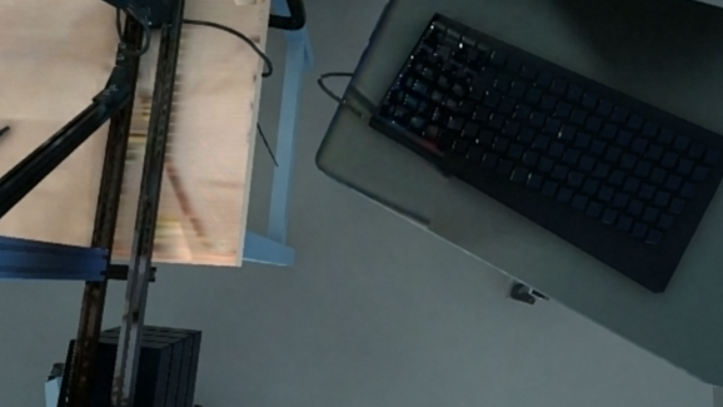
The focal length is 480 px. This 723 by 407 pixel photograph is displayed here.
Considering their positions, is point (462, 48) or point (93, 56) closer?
point (462, 48)

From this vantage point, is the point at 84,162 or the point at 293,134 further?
the point at 293,134

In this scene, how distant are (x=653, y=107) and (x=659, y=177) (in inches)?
3.28

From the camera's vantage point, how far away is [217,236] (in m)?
0.62

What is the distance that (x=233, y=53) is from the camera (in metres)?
0.66

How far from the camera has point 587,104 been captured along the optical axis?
1.802ft

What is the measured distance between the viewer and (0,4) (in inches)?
26.48

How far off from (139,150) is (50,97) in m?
0.15

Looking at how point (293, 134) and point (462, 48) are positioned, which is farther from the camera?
point (293, 134)

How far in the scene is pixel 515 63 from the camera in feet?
1.83

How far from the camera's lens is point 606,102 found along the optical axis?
0.55m

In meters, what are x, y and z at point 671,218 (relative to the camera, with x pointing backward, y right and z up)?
(-0.530, 0.336, -0.016)

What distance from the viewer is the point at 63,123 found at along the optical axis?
0.64 metres

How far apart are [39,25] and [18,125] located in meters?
0.15

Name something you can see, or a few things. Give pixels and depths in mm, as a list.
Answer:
- computer keyboard (484,128): 552 mm

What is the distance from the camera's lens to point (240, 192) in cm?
62.8

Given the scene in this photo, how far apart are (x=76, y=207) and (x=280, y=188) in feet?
2.18

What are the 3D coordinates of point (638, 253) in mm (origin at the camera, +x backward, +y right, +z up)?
(-529, 301, -54)
